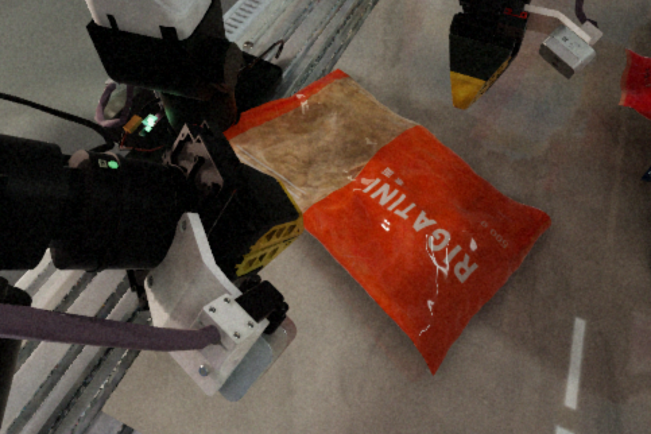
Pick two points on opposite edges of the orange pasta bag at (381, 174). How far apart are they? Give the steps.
Real size ≈ 27.3 cm
Endpoints: (304, 87), (491, 296)
Size in the image = √((491 − 304)² + (296 − 87)²) = 280 px
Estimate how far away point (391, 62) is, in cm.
52.0
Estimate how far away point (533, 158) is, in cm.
46.2
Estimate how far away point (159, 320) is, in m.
0.207
